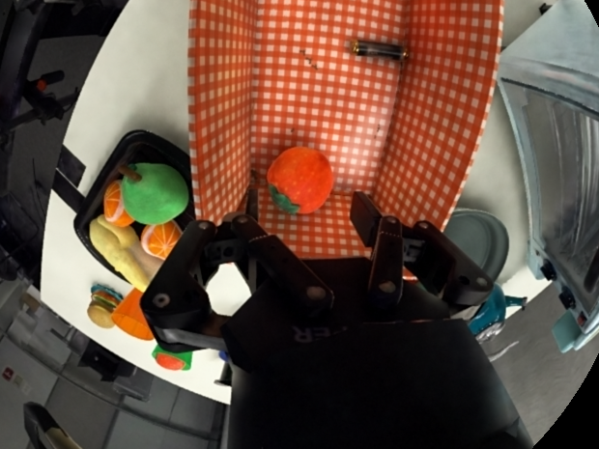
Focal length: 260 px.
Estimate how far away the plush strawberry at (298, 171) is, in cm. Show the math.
True size ≈ 5.5 cm
Edge pixels: (295, 146), (305, 213)
Size in pixels = √((305 - 295)² + (213 - 146)²) = 68 px
Distance from the camera = focal length · true size / size in pixels = 260 · 5.5 / 68 = 21.0 cm
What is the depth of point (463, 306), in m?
0.075
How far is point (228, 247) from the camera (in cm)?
11.9
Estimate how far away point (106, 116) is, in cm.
24.3
